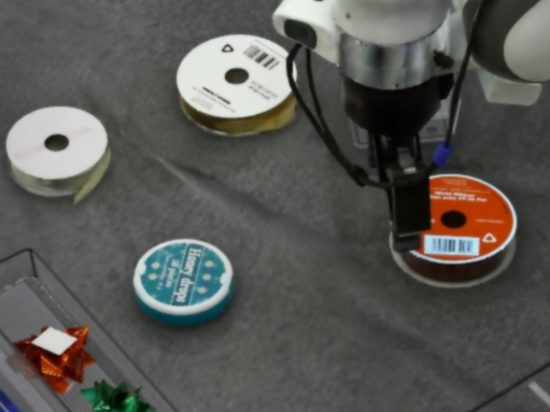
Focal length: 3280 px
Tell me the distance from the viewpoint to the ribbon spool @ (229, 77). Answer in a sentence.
Seen from the camera, the ribbon spool @ (229, 77) lies at a depth of 273 centimetres.
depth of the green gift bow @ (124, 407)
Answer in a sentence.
Relative to the camera, the green gift bow @ (124, 407) sits at a depth of 245 centimetres.
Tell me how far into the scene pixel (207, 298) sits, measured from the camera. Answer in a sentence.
The distance between the camera and pixel (207, 298) comes out to 254 centimetres.
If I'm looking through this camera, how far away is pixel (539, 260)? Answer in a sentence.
Pixel (539, 260) sits 259 centimetres from the camera.
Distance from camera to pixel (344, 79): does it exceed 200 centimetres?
yes
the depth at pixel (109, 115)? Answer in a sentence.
Pixel (109, 115) appears at a camera distance of 271 centimetres.
